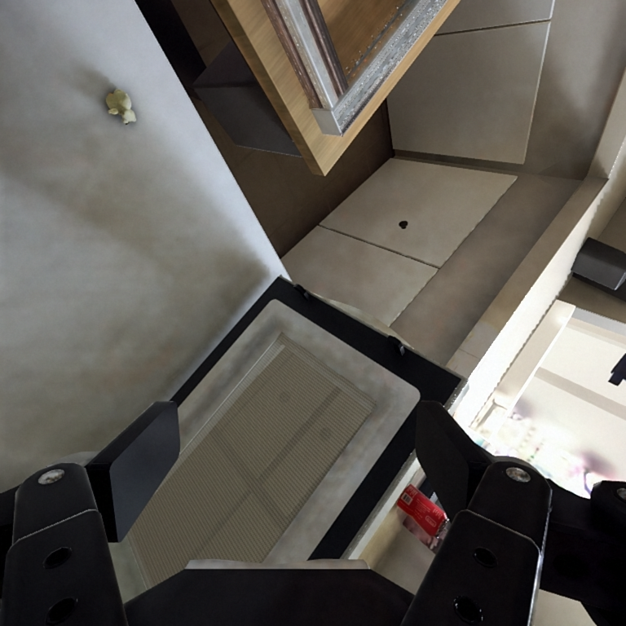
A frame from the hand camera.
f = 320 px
Input: Say how far the spot at (493, 82) is from the red can located at (413, 508).
Output: Approximately 1369 millimeters
Input: The red can located at (413, 508) — depth?
Output: Approximately 796 millimeters
Input: I want to know how far the spot at (566, 113) is from the camera.
Output: Approximately 1043 millimeters
Input: Tell me if the spot at (76, 480) is nearer to the camera than 110 millimeters.
Output: Yep
